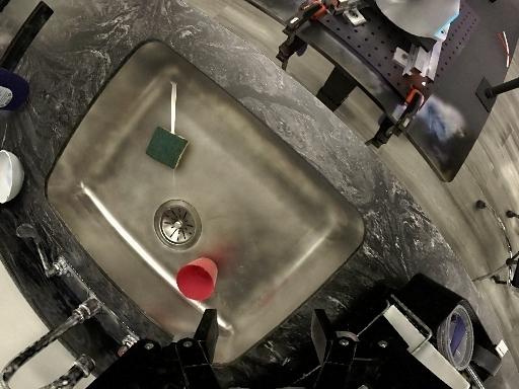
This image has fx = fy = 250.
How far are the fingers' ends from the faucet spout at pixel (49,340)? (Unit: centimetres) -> roughly 35.3 cm
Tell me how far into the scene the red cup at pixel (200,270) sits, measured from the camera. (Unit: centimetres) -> roughly 52.8 cm
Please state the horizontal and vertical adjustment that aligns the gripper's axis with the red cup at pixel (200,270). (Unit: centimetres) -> left 13.6 cm, down 10.5 cm
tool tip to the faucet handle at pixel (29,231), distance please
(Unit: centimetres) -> roughly 44.2 cm
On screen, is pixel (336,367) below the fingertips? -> yes
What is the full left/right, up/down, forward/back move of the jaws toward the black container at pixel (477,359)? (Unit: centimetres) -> right 28.5 cm, down 13.5 cm, forward 2.6 cm
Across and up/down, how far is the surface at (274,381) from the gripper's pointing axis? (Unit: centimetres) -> right 2.2 cm, down 24.9 cm
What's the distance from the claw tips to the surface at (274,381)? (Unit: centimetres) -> roughly 31.0 cm
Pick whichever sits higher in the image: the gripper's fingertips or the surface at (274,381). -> the gripper's fingertips
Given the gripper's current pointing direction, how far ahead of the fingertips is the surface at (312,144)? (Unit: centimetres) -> roughly 21.7 cm
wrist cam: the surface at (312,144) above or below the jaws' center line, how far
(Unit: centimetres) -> up 14.9 cm
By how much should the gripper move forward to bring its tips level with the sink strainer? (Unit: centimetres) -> roughly 38.2 cm
